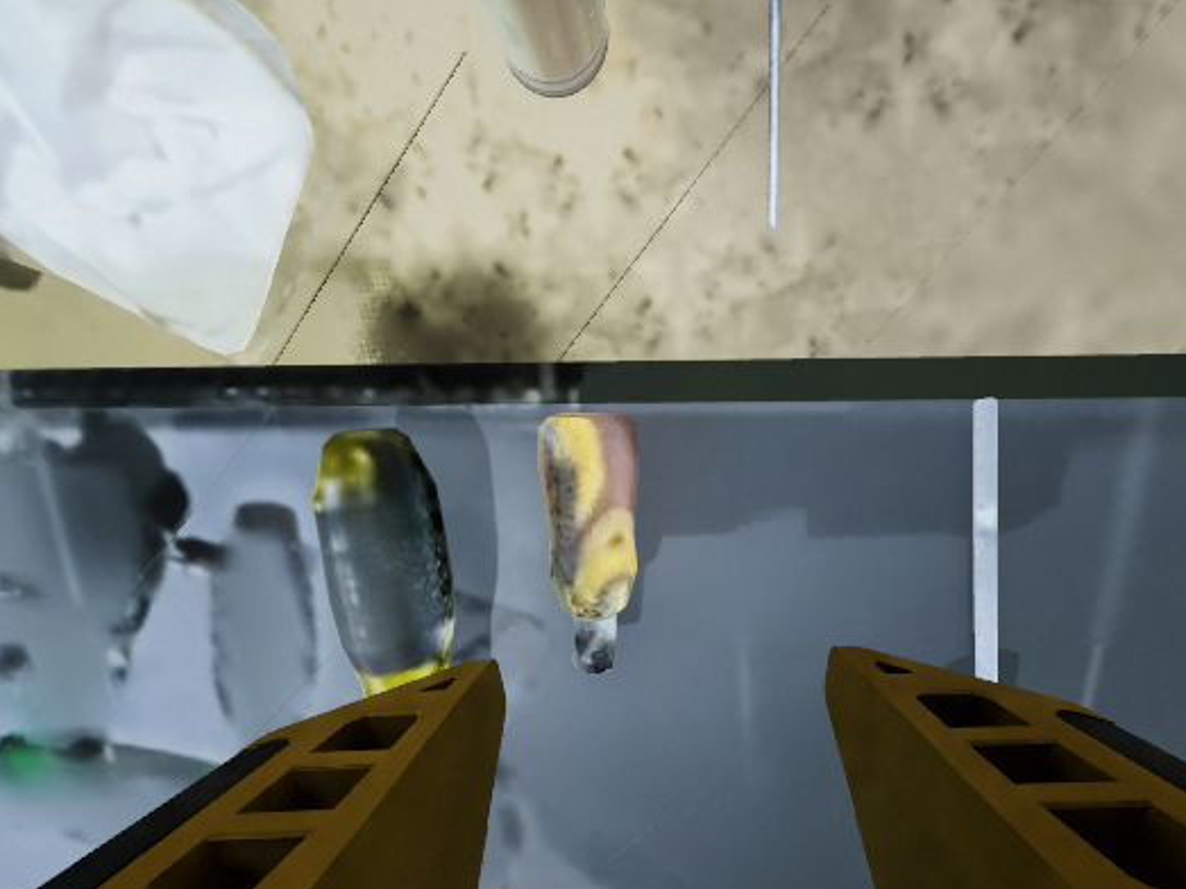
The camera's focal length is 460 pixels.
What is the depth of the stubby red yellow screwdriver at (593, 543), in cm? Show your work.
Real size ≈ 2.5 cm
Opposite edges: (548, 543), (634, 543)
Apparent size = 634 − 548 = 86 px
Distance = focal length × real size ÷ apparent size = 460 × 2.5 ÷ 86 = 13.4 cm
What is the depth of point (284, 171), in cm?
25.5
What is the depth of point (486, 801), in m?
0.083
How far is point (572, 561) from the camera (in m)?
0.133
